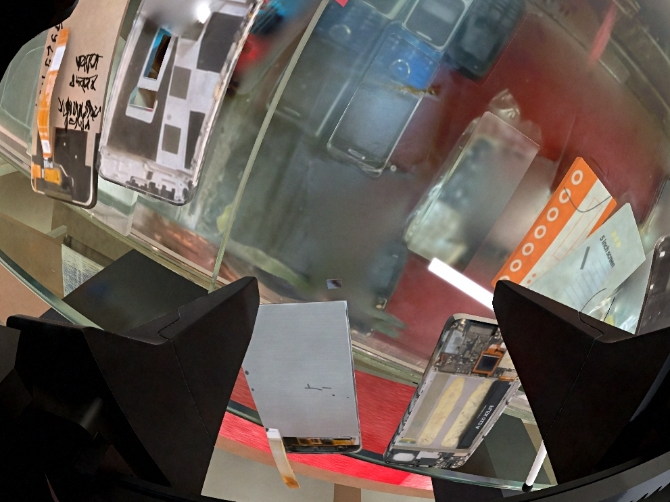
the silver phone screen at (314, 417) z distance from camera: 7.9 in.
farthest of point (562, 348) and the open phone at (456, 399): The open phone at (456, 399).
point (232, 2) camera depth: 4.7 in.
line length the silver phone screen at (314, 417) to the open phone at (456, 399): 3.7 in.
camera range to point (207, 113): 5.4 in.
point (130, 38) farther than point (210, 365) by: 1.8 in.
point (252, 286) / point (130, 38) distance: 5.7 in.
